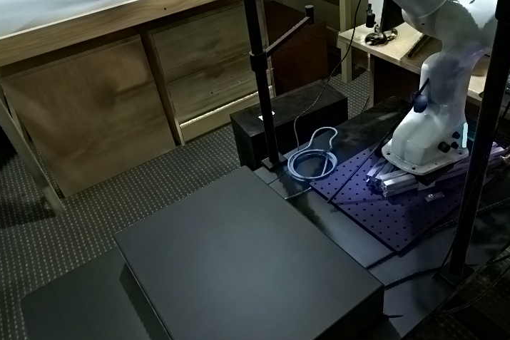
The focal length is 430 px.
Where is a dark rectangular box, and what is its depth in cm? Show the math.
Position in the image: (218, 262)
Edges: (169, 338), (336, 243)
Span in pixels = √((336 − 169)² + (338 − 243)²) = 192 px
True span ≈ 35.5 cm
Depth = focal length × true span ÷ span in pixels = 430 × 35.5 ÷ 192 = 79.5 cm
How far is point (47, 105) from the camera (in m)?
2.083
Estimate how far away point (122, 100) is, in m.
2.286
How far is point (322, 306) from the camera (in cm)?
76.7
